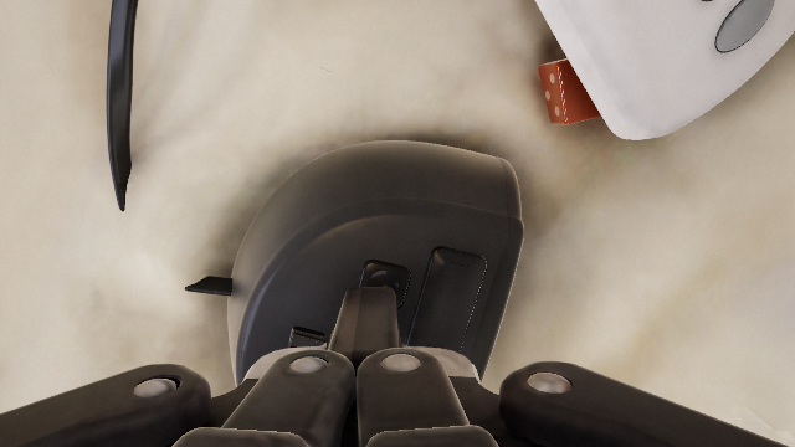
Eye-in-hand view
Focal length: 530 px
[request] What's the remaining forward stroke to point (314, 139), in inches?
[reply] 1.2 in
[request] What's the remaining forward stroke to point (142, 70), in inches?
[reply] 1.2 in
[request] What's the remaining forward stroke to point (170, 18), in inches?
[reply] 1.3 in
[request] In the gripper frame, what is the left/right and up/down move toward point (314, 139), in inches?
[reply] left 0.6 in and up 1.6 in
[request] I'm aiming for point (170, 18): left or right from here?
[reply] left
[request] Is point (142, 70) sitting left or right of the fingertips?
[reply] left
